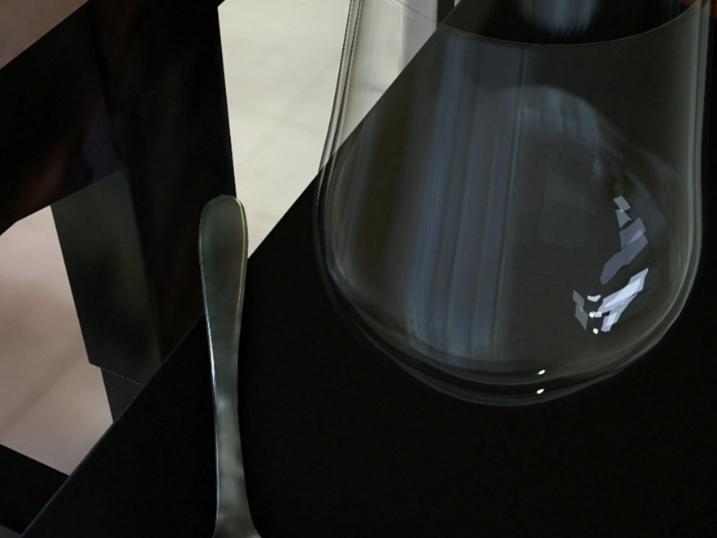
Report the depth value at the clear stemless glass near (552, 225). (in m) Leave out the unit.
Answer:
0.22
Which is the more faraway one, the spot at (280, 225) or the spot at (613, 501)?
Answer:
spot at (280, 225)
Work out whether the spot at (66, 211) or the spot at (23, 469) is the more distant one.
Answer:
spot at (23, 469)
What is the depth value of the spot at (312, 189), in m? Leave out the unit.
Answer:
0.34
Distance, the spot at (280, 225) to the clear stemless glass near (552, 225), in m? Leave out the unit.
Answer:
0.12
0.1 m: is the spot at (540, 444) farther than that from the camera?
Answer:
yes
